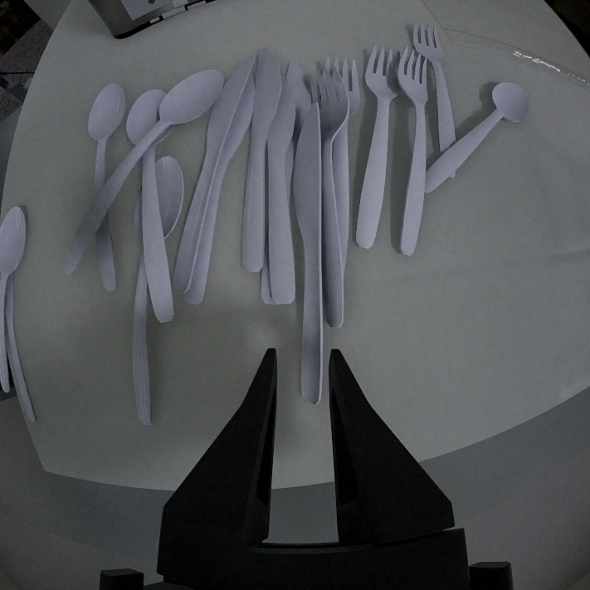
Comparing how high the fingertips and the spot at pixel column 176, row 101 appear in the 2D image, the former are lower.
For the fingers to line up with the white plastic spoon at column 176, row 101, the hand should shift 3 inches to the left.
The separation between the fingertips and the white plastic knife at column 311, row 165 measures 4 inches.
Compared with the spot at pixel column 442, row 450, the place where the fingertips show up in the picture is higher.
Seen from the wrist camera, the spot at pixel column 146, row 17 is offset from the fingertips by 5 inches to the left.
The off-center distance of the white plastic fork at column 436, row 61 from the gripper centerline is 4 inches to the right.
